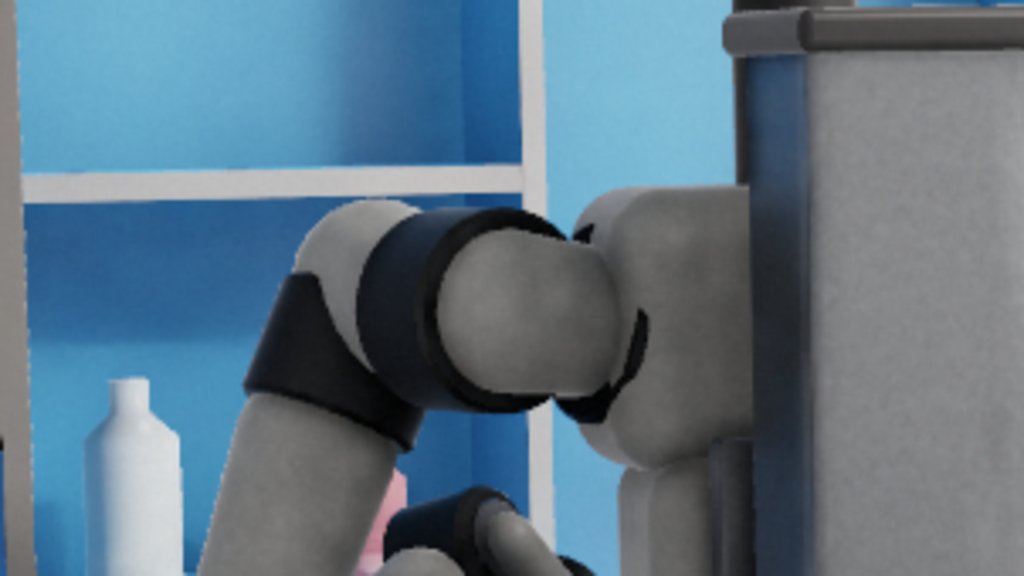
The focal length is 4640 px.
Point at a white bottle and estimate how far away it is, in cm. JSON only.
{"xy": [133, 543], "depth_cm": 276.1}
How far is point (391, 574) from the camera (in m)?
2.42
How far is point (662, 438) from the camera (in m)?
2.16
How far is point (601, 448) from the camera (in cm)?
221.5
